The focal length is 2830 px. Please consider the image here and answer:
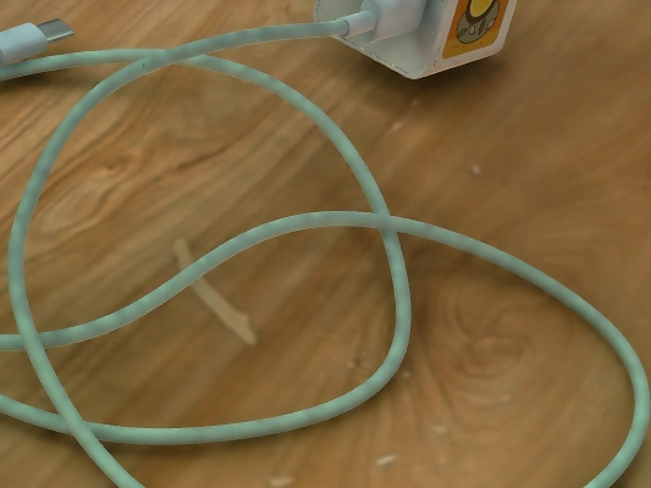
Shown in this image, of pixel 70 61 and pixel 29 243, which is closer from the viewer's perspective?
pixel 29 243

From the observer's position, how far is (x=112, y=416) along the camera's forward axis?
20.89 inches

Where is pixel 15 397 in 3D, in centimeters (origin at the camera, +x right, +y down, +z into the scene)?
(-5.8, 2.9, 53.2)

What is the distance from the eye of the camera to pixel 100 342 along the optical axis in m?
0.547

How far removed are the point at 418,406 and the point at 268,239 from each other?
5.6 cm

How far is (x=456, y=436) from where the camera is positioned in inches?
21.14

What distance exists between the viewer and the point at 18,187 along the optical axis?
582 millimetres

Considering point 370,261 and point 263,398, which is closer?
point 263,398

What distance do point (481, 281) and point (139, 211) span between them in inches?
2.81

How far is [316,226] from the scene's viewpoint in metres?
0.563

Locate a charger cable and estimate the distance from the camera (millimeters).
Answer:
[34,345], 522 millimeters

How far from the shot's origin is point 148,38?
63.0cm

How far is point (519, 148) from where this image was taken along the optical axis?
612 millimetres

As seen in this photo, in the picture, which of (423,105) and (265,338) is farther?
(423,105)

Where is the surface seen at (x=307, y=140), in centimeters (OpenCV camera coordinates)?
(-0.4, -2.2, 60.6)

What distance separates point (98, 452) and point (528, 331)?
9.8 centimetres

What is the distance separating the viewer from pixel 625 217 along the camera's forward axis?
59.7 centimetres

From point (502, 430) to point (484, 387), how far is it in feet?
0.040
